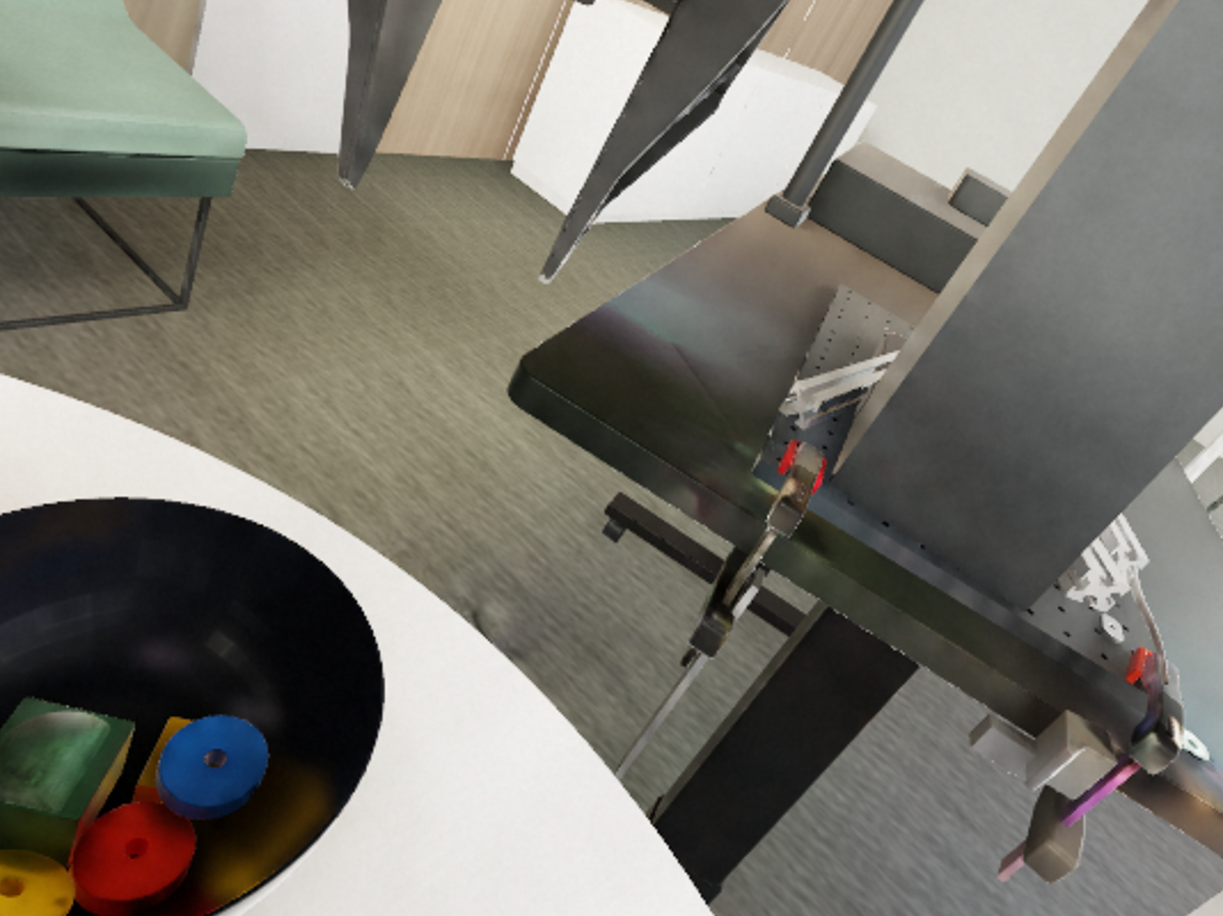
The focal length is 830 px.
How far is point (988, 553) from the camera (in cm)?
49.8
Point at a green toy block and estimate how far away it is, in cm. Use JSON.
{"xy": [46, 816], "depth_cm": 26.7}
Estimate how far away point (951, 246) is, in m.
1.112
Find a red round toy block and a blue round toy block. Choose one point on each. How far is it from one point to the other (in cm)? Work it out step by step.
Red round toy block: at (145, 878), depth ≈ 27.9 cm
Blue round toy block: at (246, 772), depth ≈ 30.9 cm
Gap in the image plane ≈ 2.8 cm
Depth gap = 30.9 - 27.9 = 3.0 cm
Total distance = sqrt(gap in the image plane^2 + depth gap^2) = sqrt(2.8^2 + 3.0^2) = 4.1 cm
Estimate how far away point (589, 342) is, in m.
0.567
